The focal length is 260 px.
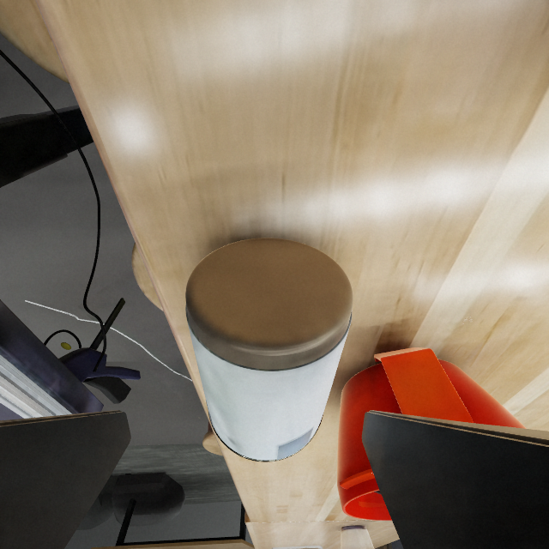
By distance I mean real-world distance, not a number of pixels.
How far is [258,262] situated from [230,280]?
0.016 meters

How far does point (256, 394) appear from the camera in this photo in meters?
0.092

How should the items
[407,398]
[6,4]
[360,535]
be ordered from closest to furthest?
[407,398]
[6,4]
[360,535]

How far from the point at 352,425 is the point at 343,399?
0.107ft

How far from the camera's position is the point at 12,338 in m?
0.275

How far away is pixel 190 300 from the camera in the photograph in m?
0.094

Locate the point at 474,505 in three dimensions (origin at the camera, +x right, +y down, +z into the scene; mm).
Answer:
(30, 34, 38)

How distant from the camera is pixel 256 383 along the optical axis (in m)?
0.088

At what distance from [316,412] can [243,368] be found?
5.8cm

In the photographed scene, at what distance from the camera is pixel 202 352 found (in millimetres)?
94

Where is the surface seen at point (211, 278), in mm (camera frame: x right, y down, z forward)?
(-25, 2, 103)

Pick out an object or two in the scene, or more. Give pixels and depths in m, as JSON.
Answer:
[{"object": "cylinder", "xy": [250, 353], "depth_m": 0.080}]

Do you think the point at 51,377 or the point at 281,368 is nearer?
the point at 281,368

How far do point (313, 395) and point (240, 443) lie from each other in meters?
0.052

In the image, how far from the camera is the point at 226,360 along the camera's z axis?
8.6 centimetres

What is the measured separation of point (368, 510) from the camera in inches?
8.22

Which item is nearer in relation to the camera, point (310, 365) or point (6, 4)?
point (310, 365)

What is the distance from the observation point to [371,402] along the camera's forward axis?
0.591 feet
